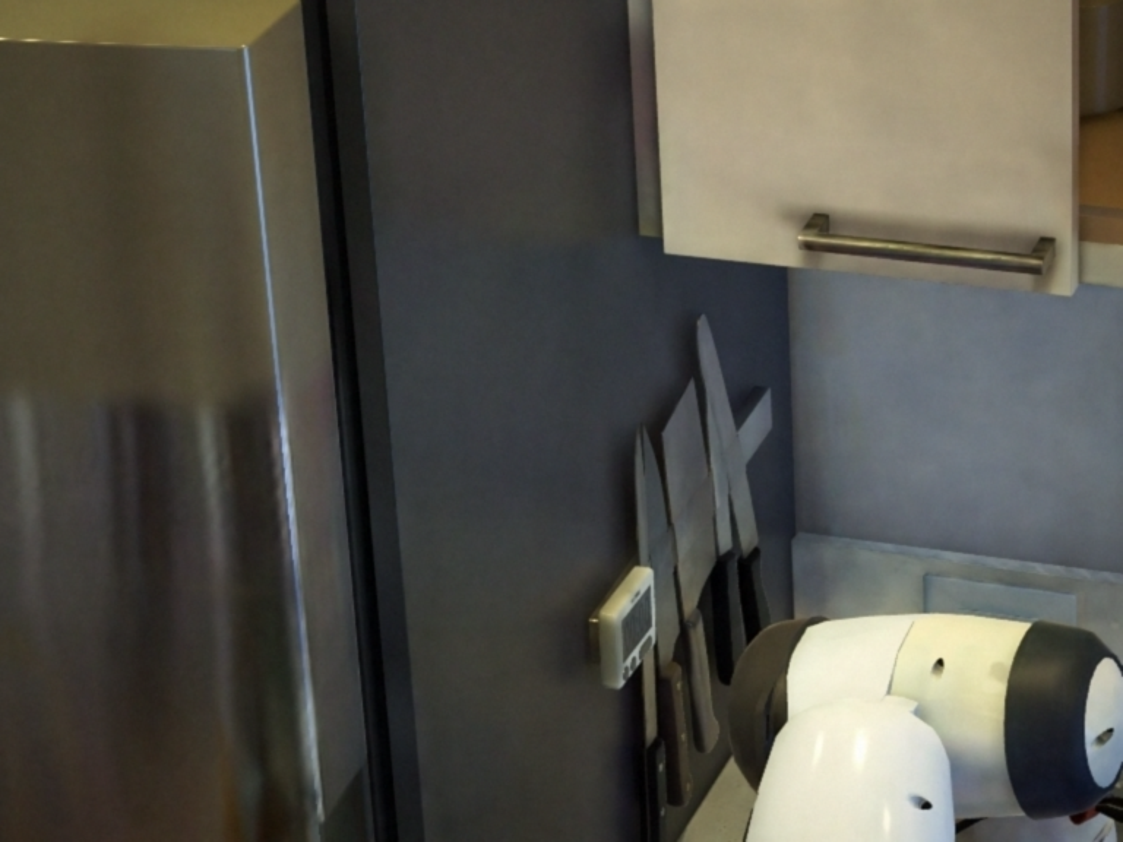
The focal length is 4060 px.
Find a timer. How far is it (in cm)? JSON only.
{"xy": [629, 630], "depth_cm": 282.6}
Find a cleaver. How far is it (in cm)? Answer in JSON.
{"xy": [689, 513], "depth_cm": 296.5}
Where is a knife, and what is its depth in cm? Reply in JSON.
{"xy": [649, 752], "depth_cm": 293.7}
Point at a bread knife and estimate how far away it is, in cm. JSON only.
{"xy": [755, 604], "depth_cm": 312.0}
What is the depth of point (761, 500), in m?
3.180
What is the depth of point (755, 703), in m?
2.161
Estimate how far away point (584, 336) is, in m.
2.750
